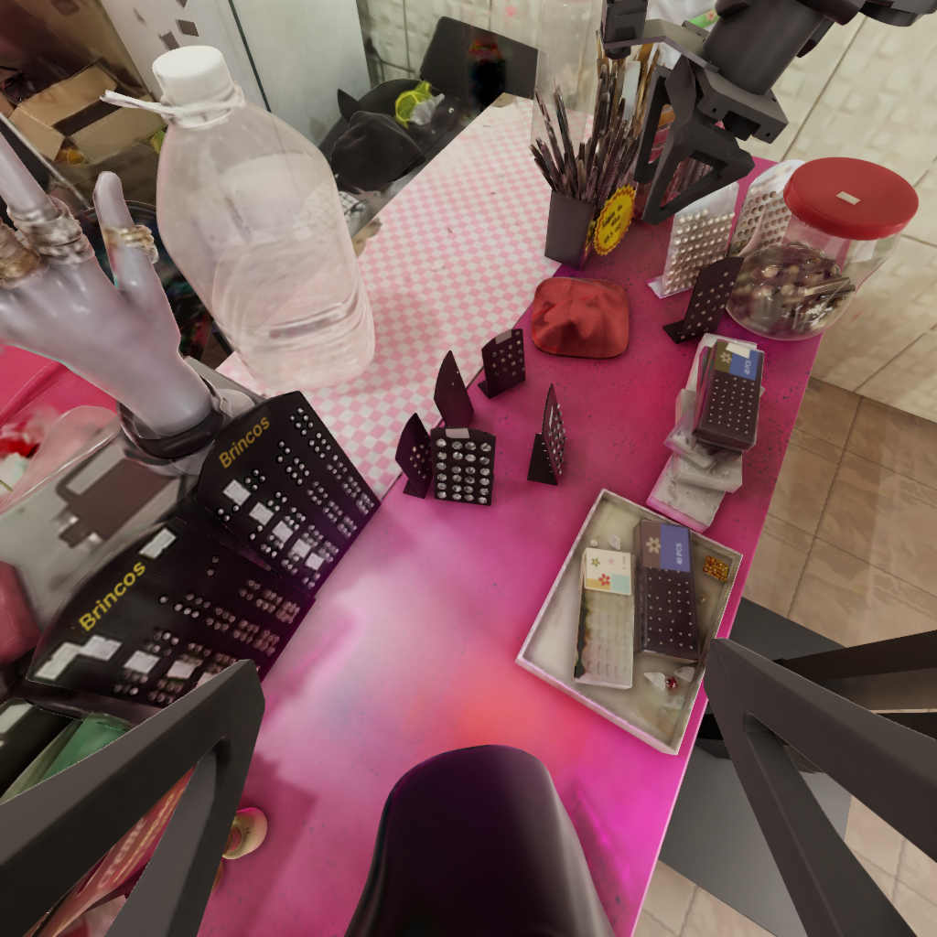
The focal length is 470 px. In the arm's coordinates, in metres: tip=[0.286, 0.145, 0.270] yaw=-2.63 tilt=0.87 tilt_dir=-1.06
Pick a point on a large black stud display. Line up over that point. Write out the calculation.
Large black stud display: at (155, 589)
Where the gripper would land: (485, 706)
Offset right in the picture ≈ -0.215 m
Offset up in the picture ≈ 0.076 m
Picture right, in the arm's axes = (cos(yaw), sin(yaw)) = (cos(-2.63), sin(-2.63)) = (-0.872, -0.490)
Picture up, in the arm's axes = (-sin(yaw), cos(yaw)) = (0.490, -0.872)
Move = offset right × picture right + offset up × picture up = -0.215 × (-0.872, -0.490) + 0.076 × (0.490, -0.872) = (0.225, 0.039) m
New position = tip + move = (0.286, 0.145) + (0.225, 0.039) = (0.511, 0.184) m
Distance to move = √(0.225² + 0.039²) = 0.228 m
Lined up to begin with (within 0.02 m)? 0.228 ≥ 0.02, so no
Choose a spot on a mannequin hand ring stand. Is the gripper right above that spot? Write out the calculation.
Mannequin hand ring stand: at (43, 299)
Where the gripper would land: (485, 706)
Offset right in the picture ≈ -0.208 m
Offset up in the picture ≈ 0.185 m
Picture right, in the arm's axes = (cos(yaw), sin(yaw)) = (cos(-2.63), sin(-2.63)) = (-0.872, -0.490)
Picture up, in the arm's axes = (-sin(yaw), cos(yaw)) = (0.490, -0.872)
Move = offset right × picture right + offset up × picture up = -0.208 × (-0.872, -0.490) + 0.185 × (0.490, -0.872) = (0.272, -0.059) m
New position = tip + move = (0.286, 0.145) + (0.272, -0.059) = (0.558, 0.086) m
Distance to move = √(0.272² + (-0.059)²) = 0.278 m
Lined up (within 0.02 m)? 0.278 ≥ 0.02, so no
